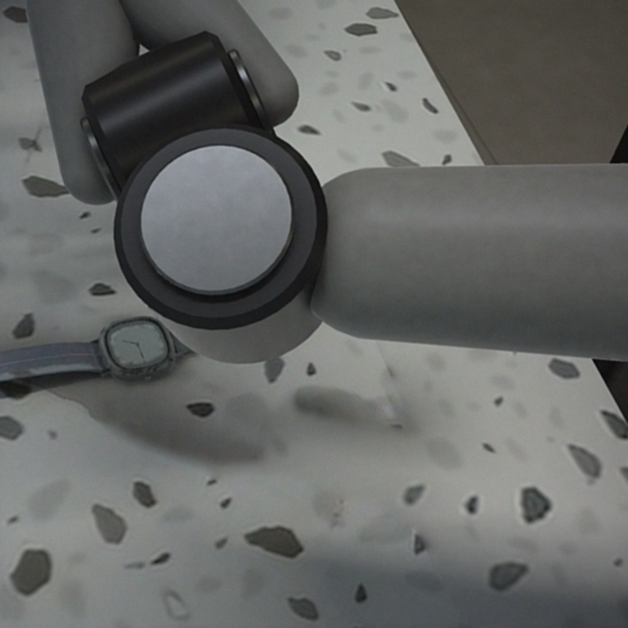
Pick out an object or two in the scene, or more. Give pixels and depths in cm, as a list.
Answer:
- grey wristwatch (126, 341): 57.1 cm

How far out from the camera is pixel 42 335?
0.575 metres

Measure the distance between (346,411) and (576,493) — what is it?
0.111 m

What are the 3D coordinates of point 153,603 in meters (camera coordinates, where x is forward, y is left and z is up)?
(0.500, 0.065, -0.117)

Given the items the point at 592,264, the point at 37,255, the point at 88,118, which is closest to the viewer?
the point at 592,264

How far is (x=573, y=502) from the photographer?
1.850ft

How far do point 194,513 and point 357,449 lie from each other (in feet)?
0.269

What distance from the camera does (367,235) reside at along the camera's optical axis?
14.16 inches

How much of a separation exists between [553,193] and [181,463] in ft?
0.810

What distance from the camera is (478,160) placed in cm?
70.0

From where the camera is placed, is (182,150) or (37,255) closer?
(182,150)

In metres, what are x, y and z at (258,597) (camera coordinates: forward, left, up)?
(0.509, 0.023, -0.116)

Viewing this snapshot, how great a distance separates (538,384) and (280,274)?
0.277 metres

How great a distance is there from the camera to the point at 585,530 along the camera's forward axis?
55.5cm

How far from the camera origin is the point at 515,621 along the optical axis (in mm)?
521

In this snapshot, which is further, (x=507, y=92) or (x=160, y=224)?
(x=507, y=92)

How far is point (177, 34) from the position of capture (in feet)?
1.360

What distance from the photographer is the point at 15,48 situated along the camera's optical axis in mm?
698
